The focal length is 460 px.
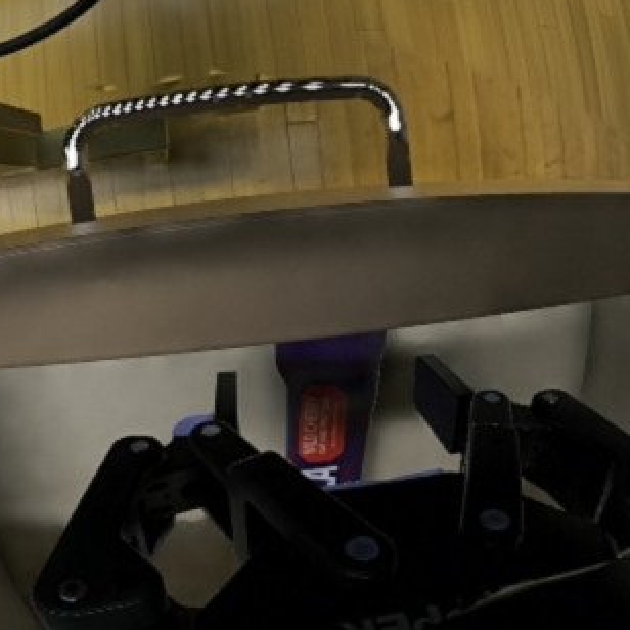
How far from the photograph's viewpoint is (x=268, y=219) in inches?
2.35

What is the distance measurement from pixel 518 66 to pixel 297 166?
0.565 m

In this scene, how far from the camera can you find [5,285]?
5.6 centimetres

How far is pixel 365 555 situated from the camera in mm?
68

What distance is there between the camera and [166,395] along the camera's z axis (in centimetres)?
19.1

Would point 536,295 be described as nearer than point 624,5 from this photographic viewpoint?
Yes

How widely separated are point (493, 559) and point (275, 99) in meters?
0.128

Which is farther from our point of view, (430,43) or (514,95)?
(514,95)

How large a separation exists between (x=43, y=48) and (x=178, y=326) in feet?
3.157

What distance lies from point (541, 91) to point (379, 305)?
1079mm

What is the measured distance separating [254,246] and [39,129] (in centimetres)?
29.4

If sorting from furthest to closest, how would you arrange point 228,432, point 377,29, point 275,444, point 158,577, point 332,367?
1. point 377,29
2. point 275,444
3. point 332,367
4. point 228,432
5. point 158,577

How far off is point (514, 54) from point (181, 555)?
107.6 centimetres

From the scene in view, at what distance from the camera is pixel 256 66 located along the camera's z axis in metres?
0.770

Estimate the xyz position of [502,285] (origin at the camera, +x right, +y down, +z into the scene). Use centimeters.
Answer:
(3.0, -0.4, 6.8)

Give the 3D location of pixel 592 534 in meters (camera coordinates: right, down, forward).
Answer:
(0.058, 0.043, 0.073)

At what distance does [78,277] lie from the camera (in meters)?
0.057

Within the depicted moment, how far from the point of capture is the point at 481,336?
20.8 cm

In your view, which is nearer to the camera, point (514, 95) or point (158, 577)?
point (158, 577)

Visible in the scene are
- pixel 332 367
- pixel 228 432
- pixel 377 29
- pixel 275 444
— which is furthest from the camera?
pixel 377 29

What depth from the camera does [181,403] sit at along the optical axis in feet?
0.634

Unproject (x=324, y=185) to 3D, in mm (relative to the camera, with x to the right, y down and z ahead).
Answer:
(22, -249, 853)

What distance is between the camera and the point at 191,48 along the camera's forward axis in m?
0.739
